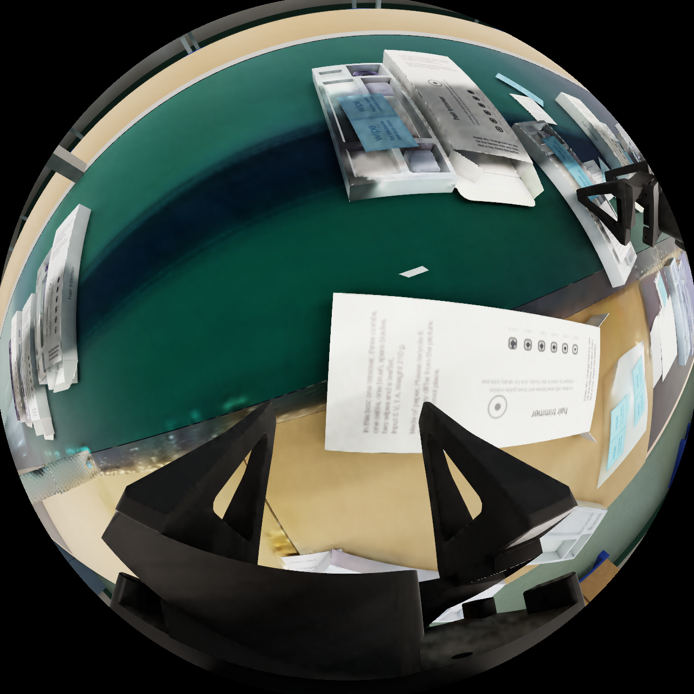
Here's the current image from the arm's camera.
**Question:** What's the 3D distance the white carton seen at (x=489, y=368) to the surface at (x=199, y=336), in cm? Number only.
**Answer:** 23.9

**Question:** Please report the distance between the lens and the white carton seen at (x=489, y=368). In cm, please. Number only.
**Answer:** 15.0

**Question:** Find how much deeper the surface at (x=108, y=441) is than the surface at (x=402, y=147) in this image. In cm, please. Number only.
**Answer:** 2.8

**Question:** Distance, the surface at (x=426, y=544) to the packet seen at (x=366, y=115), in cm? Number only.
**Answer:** 44.0

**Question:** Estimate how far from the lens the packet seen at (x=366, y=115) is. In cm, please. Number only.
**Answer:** 16.3

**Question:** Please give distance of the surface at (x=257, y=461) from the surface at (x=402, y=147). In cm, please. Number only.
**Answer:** 26.3

